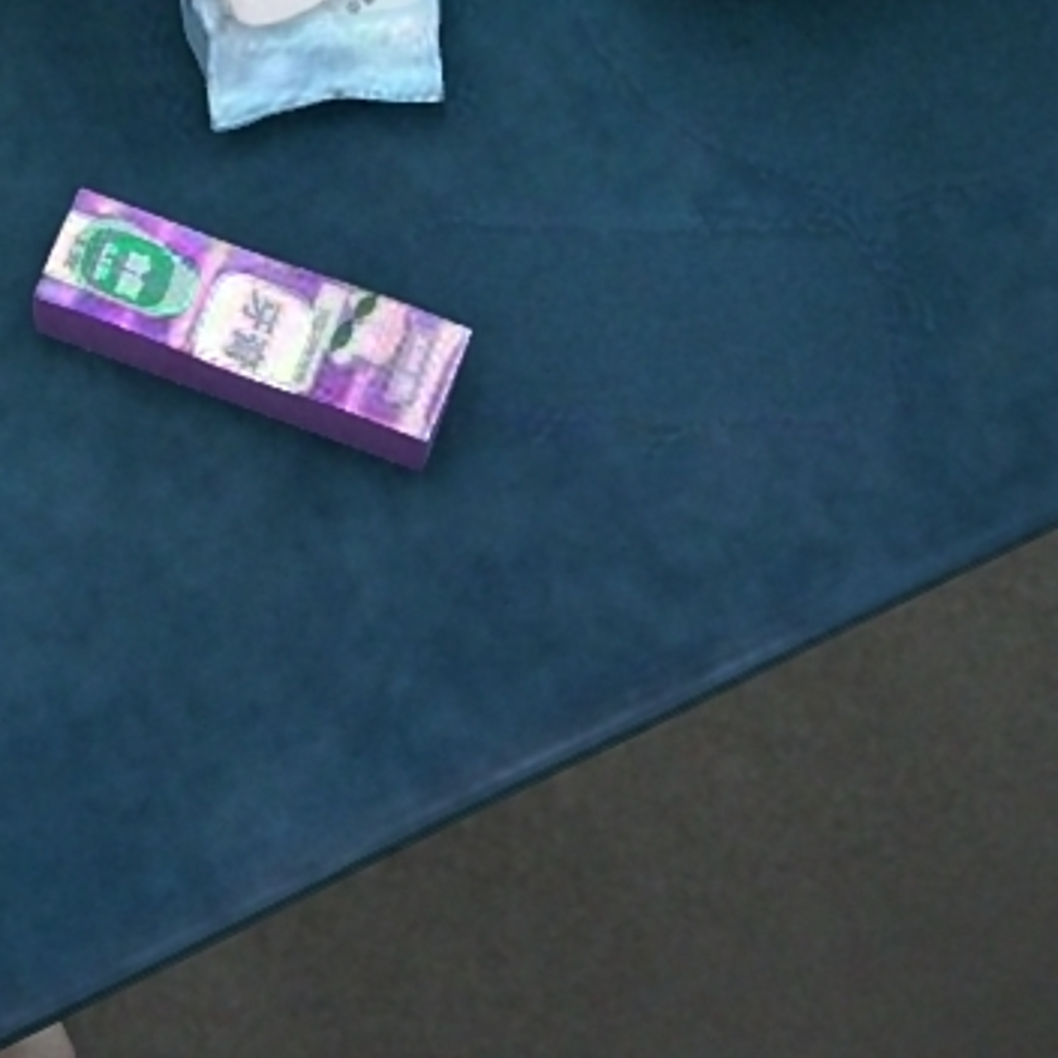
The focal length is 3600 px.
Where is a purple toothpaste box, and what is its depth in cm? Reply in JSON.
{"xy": [347, 347], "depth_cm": 154.2}
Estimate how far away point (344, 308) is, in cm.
154.7
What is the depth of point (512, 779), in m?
1.529
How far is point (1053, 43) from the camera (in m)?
1.615
